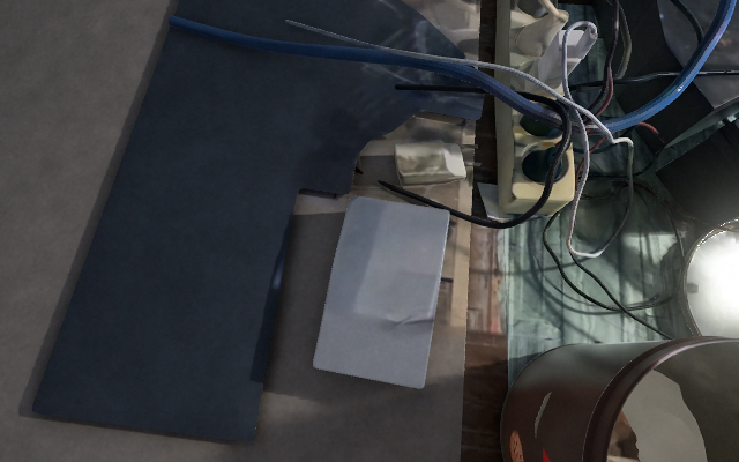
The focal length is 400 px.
Query: I need the actual distance from point (366, 113) to the black cable at (537, 206), not the on-screen one.
Result: roughly 179 mm
Query: Between the white cable at (575, 202) and the white box at (371, 328), how far is it?
Result: roughly 181 mm
Query: How far is the blue hose at (554, 121) away from point (505, 140)?
Result: roughly 84 mm
Query: Could you estimate how far the black cable at (537, 206) is from the camera?
Result: roughly 296 mm
Query: how far past the white box at (371, 328) is point (146, 260), depth-wise
Result: roughly 53 mm
Query: 600 mm: is the white cable at (575, 202) farther than that from the camera? True or false?
Result: false
Query: what is distance of the blue hose at (554, 121) to the camera
Result: roughly 303 mm
